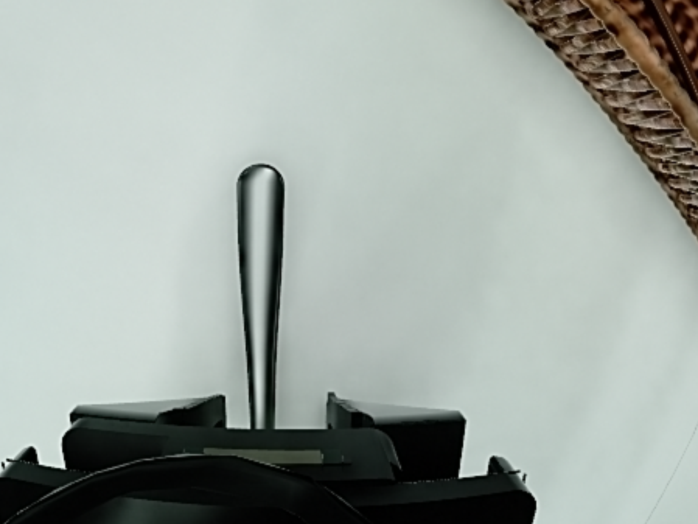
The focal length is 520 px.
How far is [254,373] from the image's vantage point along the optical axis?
186 mm

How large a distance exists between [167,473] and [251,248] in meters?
0.116

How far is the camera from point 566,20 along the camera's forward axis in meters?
0.153

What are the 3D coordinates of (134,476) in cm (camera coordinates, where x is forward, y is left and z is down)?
(6.6, 3.0, 3.2)

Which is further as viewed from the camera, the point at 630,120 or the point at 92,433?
the point at 630,120

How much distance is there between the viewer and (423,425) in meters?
0.109

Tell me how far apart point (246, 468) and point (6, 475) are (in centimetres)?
4.9

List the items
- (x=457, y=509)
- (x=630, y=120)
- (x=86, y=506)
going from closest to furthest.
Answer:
(x=86, y=506) < (x=457, y=509) < (x=630, y=120)

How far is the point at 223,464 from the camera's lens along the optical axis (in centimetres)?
7.0

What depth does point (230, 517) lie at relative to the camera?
8.0cm

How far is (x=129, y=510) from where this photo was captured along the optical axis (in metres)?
0.079

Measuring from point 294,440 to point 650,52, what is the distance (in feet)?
0.482

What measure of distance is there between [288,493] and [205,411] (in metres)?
0.077

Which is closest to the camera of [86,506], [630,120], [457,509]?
[86,506]

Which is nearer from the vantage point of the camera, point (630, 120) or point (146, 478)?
point (146, 478)

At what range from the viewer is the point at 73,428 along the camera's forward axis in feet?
0.315

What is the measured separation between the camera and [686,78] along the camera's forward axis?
0.583 feet

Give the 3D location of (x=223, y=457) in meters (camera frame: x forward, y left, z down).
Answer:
(0.070, 0.017, 0.029)

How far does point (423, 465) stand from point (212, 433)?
0.047 m

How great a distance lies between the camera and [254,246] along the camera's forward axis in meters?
0.177

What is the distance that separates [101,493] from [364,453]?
0.050m

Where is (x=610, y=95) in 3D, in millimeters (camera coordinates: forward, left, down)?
(179, -103, -61)

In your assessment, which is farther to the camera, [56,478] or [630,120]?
[630,120]
